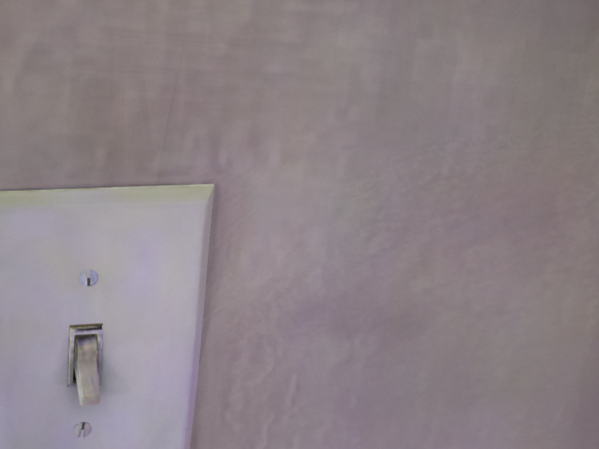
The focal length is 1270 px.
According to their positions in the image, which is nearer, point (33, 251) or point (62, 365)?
point (33, 251)

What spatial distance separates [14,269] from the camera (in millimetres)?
401

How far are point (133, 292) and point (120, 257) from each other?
0.014 meters

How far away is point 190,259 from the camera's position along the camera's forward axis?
16.51 inches

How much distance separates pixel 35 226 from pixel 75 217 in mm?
13

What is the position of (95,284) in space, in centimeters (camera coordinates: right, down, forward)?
(-6.7, 2.0, 41.5)

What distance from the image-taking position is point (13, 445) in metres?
0.433

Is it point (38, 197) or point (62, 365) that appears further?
point (62, 365)

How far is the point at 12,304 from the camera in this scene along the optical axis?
1.336 ft

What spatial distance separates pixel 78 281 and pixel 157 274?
0.026m

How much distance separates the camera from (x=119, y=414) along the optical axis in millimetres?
442

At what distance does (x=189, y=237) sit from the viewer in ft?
1.361

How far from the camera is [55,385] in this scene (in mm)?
429

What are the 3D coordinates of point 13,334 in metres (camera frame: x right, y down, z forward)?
(-0.093, 0.036, 0.413)

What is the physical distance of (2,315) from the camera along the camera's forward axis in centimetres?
40.8

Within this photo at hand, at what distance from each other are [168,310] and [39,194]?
0.062m
